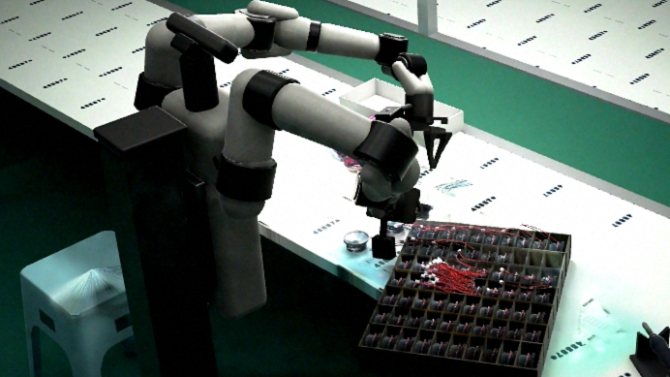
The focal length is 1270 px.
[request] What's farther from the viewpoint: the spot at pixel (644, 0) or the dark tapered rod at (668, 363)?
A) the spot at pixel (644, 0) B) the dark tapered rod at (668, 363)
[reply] A
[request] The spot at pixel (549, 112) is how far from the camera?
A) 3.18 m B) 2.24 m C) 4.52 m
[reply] A
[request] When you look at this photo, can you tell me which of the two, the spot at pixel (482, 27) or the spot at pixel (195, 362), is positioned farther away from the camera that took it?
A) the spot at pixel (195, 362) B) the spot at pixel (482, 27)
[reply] B
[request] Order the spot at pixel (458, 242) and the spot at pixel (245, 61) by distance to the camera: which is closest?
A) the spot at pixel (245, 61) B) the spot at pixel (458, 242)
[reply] B
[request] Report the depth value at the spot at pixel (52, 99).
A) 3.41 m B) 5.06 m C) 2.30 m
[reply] A
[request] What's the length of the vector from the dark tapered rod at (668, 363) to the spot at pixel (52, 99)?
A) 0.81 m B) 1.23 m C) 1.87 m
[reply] C
